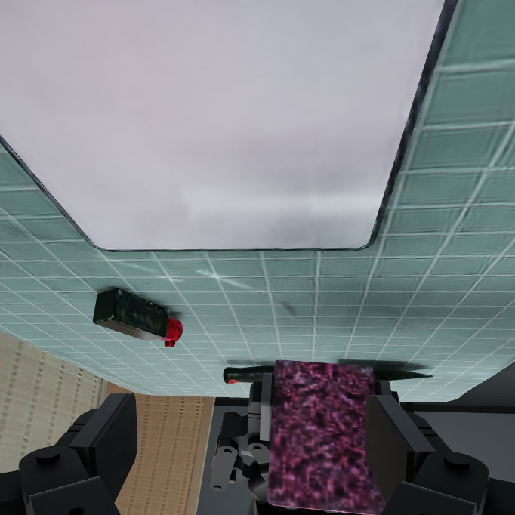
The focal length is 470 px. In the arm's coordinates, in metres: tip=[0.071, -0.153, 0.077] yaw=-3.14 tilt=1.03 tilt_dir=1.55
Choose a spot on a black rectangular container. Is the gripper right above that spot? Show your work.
Black rectangular container: pixel (142, 320)
Where the gripper would land: (264, 58)
Gap right in the picture ≈ -0.121 m
Gap up in the picture ≈ -0.319 m
Picture right, in the arm's axes = (cos(yaw), sin(yaw)) = (cos(-3.14), sin(-3.14)) = (-1.000, -0.002)
Picture up, in the arm's axes = (-sin(yaw), cos(yaw)) = (0.002, -1.000)
Move = gap right × picture right + gap up × picture up = -0.121 × (-1.000, -0.002) + (-0.319) × (0.002, -1.000) = (0.120, 0.319) m
Goal = tip + move = (0.071, -0.153) + (0.120, 0.319) = (0.191, 0.166) m
Distance to move = √(0.120² + 0.319²) = 0.341 m
Lined up (within 0.02 m)? 0.341 ≥ 0.02, so no
